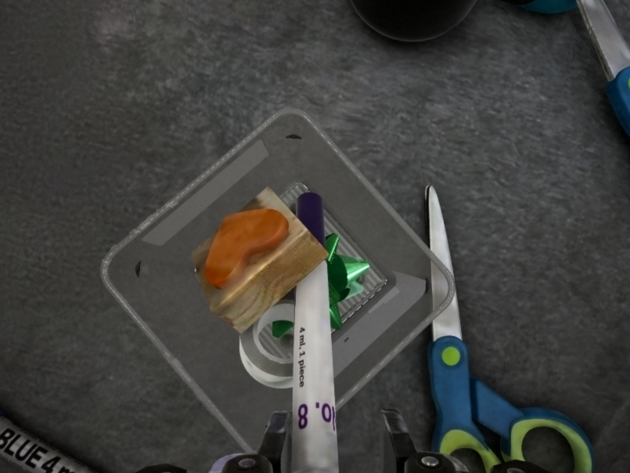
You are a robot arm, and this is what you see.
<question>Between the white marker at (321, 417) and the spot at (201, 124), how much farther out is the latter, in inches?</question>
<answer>It's 4.0 inches farther away.</answer>
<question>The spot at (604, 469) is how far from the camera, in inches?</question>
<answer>I'd say 8.8 inches.</answer>
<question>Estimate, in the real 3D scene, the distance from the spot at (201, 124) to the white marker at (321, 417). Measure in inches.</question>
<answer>Best guess: 6.9 inches.</answer>
